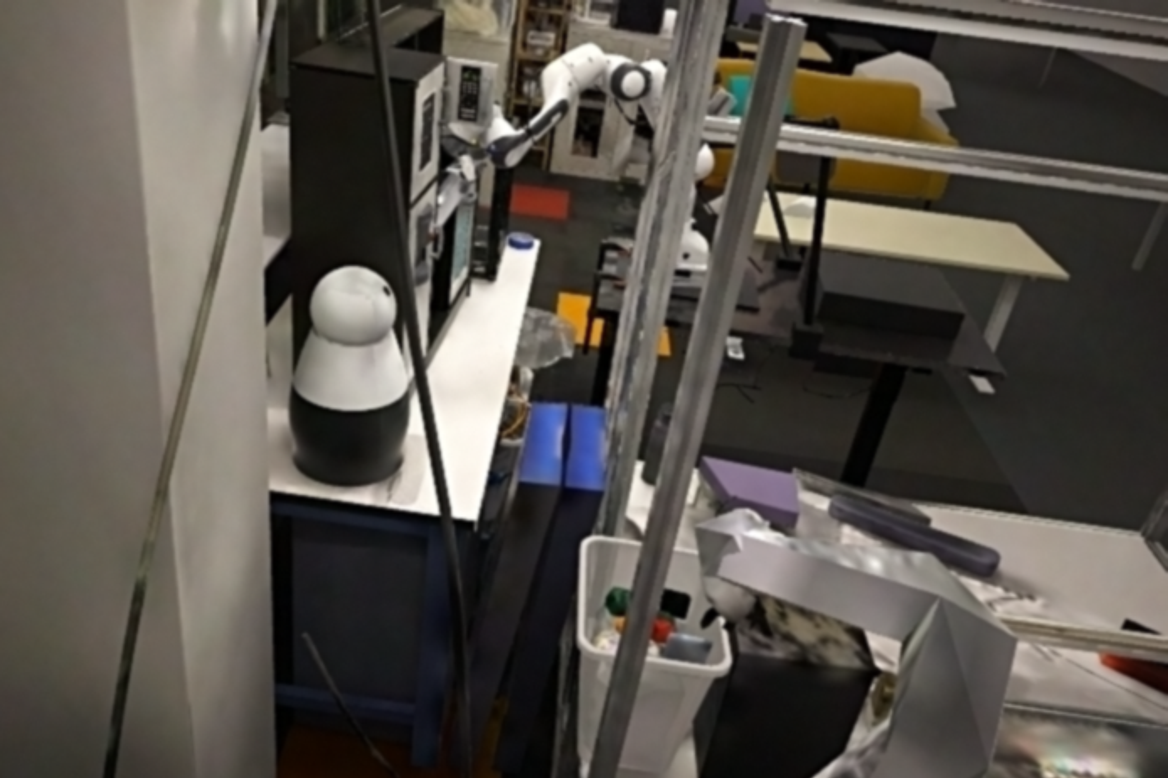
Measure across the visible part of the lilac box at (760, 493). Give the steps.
Real size ≈ 23.4 cm
Opposite edges: (708, 483), (797, 501)
Apparent size = √((797 - 708)² + (501 - 483)²) = 91 px
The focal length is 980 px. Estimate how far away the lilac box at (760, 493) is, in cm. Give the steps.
Distance from the camera = focal length · real size / apparent size = 980 · 23.4 / 91 = 252.0 cm
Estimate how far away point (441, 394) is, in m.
2.744
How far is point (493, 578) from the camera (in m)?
2.327
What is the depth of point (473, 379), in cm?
283.8
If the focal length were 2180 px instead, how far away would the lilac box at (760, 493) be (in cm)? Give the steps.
Distance from the camera = focal length · real size / apparent size = 2180 · 23.4 / 91 = 560.6 cm
